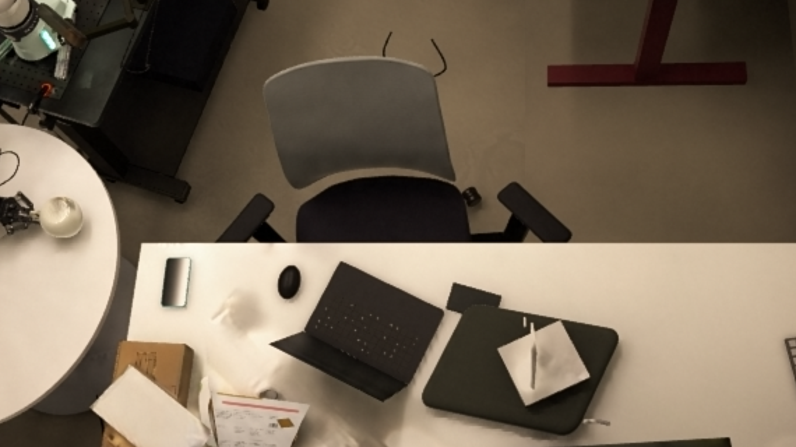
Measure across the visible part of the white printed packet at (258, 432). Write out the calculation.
True span ≈ 25.6 cm
Endpoints: (199, 416), (294, 442)
Apparent span = √((294 − 199)² + (442 − 416)²) = 98 px
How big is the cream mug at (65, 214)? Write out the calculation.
True span ≈ 11.2 cm
Endpoints: (44, 229), (79, 205)
Apparent span = √((79 − 44)² + (229 − 205)²) = 42 px
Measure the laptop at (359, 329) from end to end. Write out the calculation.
True span ≈ 30.3 cm
Endpoints: (315, 307), (421, 360)
Apparent span = √((421 − 315)² + (360 − 307)²) = 119 px
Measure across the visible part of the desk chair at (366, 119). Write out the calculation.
True span ≈ 44.0 cm
Endpoints: (270, 125), (442, 116)
Apparent span = √((442 − 270)² + (125 − 116)²) = 172 px
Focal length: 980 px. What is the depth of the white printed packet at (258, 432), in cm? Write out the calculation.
Depth = focal length × true span ÷ apparent span = 980 × 25.6 ÷ 98 = 256.0 cm
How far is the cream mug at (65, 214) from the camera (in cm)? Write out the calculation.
Depth = focal length × true span ÷ apparent span = 980 × 11.2 ÷ 42 = 261.3 cm
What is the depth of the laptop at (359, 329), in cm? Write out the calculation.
Depth = focal length × true span ÷ apparent span = 980 × 30.3 ÷ 119 = 249.5 cm
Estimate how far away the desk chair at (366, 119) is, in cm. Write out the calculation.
Depth = focal length × true span ÷ apparent span = 980 × 44.0 ÷ 172 = 250.7 cm
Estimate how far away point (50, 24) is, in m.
2.487
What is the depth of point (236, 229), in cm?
272.3
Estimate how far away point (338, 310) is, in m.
2.511
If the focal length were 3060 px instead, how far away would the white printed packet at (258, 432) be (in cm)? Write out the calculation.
Depth = focal length × true span ÷ apparent span = 3060 × 25.6 ÷ 98 = 799.3 cm
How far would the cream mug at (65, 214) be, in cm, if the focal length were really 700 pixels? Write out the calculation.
Depth = focal length × true span ÷ apparent span = 700 × 11.2 ÷ 42 = 186.7 cm
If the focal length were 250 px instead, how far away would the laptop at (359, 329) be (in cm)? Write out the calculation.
Depth = focal length × true span ÷ apparent span = 250 × 30.3 ÷ 119 = 63.7 cm
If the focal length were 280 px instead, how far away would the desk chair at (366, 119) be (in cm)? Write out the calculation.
Depth = focal length × true span ÷ apparent span = 280 × 44.0 ÷ 172 = 71.6 cm
